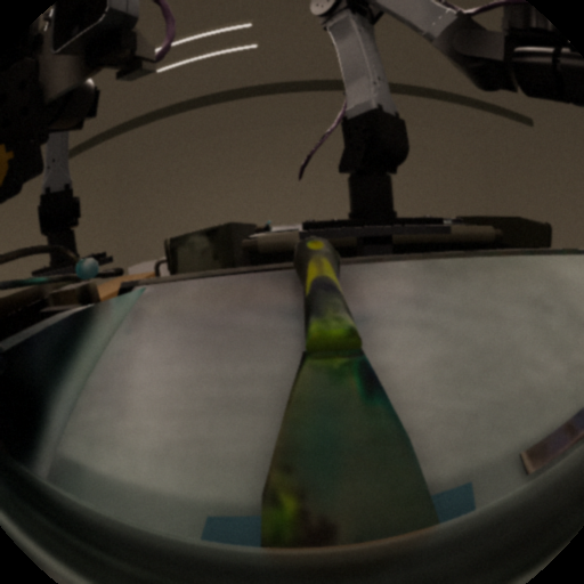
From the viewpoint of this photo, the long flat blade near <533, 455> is 62 mm away.
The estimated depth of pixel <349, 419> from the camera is 96 mm.
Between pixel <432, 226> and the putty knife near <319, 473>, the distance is 323 mm.
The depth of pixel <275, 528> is 63 mm.
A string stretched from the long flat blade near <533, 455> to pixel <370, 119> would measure 344 mm.
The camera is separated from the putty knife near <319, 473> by 79 mm.
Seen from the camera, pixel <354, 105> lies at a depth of 270 mm.
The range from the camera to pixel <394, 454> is 81 mm.
